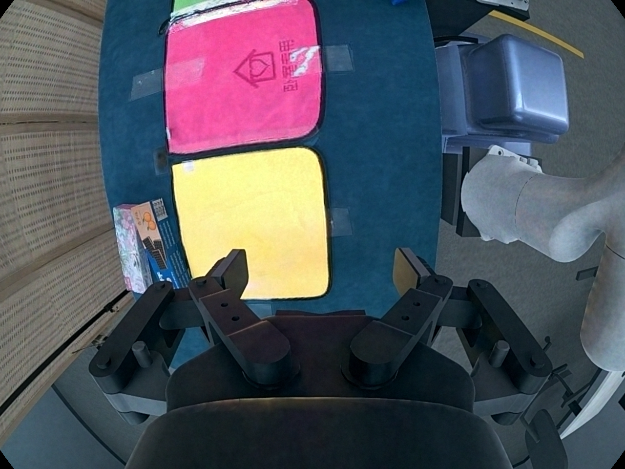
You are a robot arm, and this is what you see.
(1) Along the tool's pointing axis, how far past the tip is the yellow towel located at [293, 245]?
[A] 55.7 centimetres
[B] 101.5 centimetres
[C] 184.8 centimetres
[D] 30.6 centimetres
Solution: [D] 30.6 centimetres
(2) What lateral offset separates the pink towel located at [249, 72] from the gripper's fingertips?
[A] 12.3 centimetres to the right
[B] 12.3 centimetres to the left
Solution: [B] 12.3 centimetres to the left
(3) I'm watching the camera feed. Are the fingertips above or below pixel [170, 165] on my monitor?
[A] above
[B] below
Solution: [B] below
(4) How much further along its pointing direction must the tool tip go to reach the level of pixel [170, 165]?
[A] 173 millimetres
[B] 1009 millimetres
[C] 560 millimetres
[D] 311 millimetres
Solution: [D] 311 millimetres
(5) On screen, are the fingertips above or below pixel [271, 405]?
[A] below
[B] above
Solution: [B] above
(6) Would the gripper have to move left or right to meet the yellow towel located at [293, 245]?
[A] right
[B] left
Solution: [B] left
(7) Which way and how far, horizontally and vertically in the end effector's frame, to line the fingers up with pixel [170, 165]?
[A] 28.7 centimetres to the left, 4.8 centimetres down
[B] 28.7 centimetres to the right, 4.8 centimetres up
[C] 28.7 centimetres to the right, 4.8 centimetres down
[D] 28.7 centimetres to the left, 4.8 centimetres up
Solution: [D] 28.7 centimetres to the left, 4.8 centimetres up
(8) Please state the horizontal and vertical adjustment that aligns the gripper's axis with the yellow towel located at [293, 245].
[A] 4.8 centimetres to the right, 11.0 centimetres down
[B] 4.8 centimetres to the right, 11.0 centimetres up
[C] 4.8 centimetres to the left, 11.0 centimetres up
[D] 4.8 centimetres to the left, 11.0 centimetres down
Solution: [D] 4.8 centimetres to the left, 11.0 centimetres down
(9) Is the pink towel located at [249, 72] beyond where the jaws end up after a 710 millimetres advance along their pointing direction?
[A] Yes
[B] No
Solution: [B] No
